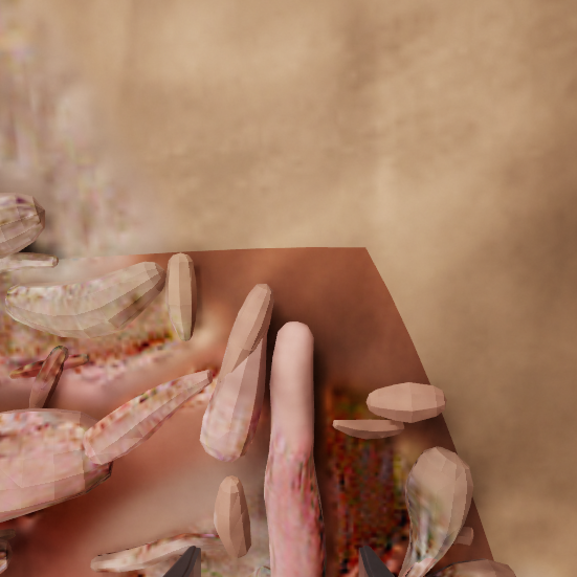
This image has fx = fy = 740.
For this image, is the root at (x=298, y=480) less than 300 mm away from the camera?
Yes

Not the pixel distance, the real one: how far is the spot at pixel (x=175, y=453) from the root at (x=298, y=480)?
Around 35 mm, point to point.

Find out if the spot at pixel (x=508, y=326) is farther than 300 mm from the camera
No

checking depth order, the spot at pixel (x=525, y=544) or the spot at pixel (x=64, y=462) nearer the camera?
The spot at pixel (x=64, y=462).

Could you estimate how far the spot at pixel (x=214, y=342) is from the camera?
Roughly 188 mm.

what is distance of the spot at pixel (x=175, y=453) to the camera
Roughly 196 mm.

